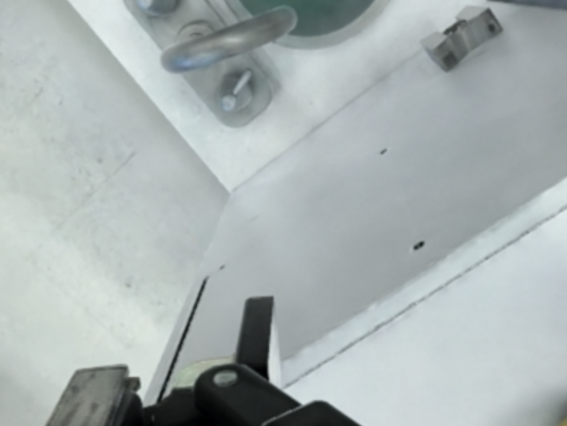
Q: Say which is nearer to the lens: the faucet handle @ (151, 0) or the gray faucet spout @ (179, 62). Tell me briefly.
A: It's the gray faucet spout.
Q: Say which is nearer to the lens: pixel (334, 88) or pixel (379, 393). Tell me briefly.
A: It's pixel (379, 393).
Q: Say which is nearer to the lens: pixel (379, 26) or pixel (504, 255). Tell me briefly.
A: It's pixel (504, 255).
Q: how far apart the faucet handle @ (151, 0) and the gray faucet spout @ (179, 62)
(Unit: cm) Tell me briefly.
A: Looks like 10.5 centimeters.
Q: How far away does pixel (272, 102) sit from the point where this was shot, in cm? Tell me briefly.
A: 59.7 centimeters or so.
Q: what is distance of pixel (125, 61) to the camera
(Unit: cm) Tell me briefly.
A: It's 59.1 centimeters away.
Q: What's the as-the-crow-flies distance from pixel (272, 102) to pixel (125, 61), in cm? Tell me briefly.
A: Straight line: 13.8 centimeters.
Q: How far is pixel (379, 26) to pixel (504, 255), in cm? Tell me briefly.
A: Approximately 38.5 centimeters.
